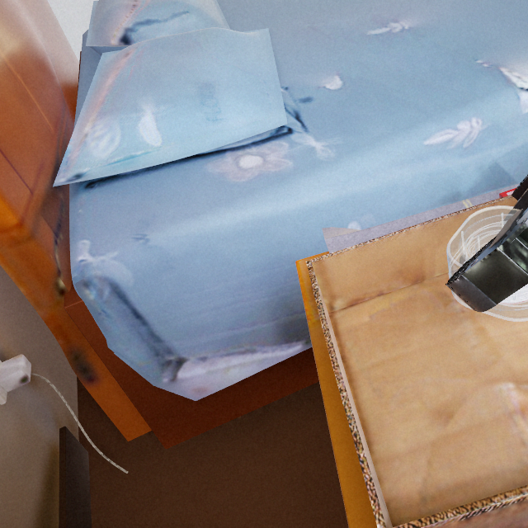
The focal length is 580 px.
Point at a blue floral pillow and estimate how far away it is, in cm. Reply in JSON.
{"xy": [118, 125], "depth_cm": 113.5}
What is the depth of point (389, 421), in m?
0.42
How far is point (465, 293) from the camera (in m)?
0.34
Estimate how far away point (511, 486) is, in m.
0.36
